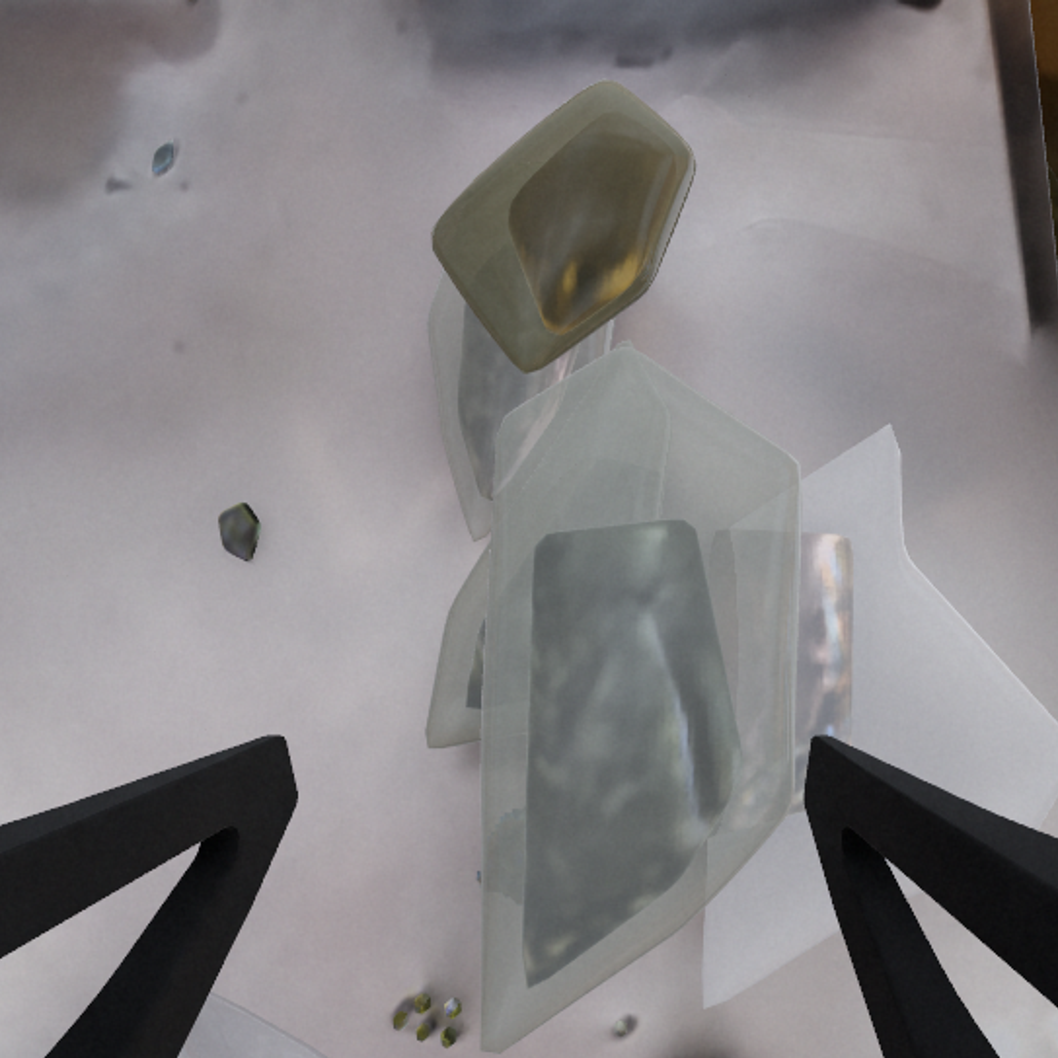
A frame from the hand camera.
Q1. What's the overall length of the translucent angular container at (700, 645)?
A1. 14.7 centimeters

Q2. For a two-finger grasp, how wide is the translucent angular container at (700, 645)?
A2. 7.6 centimeters

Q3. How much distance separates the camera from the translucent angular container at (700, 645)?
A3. 12.4 centimeters

